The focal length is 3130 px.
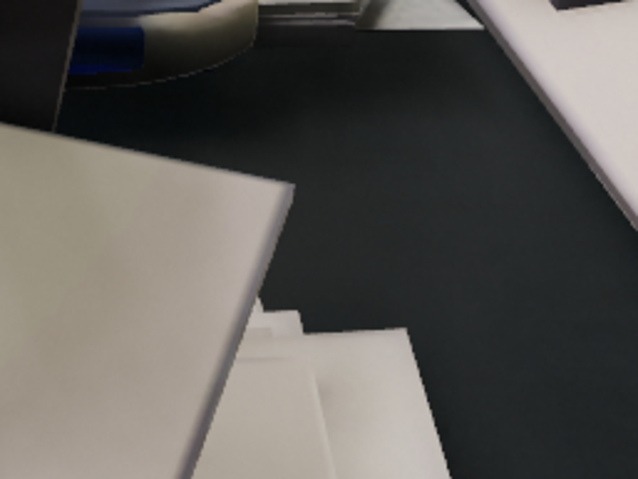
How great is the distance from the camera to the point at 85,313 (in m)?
0.288

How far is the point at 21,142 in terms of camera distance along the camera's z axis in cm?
30.7

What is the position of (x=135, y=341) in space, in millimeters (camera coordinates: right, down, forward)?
(-17, 9, 286)

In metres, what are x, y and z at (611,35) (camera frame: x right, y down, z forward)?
(0.040, -0.028, 0.427)

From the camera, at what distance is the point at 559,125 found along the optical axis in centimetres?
41.3

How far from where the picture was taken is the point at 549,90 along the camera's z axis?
0.416m

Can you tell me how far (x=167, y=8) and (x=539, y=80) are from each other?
0.054m

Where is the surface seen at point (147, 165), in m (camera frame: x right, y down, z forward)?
(-0.017, -0.007, 0.306)

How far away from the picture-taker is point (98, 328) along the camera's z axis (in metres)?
0.287

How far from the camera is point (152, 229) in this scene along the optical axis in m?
0.299

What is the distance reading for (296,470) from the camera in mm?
337

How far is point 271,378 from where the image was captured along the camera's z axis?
348mm

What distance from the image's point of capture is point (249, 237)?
0.299 metres

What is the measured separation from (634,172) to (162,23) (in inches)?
2.51
